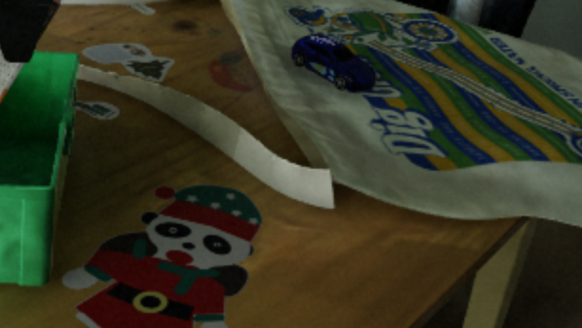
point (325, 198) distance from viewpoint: 0.468 m
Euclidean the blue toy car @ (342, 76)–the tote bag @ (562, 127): 0.157 m
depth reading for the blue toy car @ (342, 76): 0.589 m
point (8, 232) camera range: 0.360 m
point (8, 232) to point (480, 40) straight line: 0.482 m
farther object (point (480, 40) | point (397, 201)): point (480, 40)
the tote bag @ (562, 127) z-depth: 0.587 m
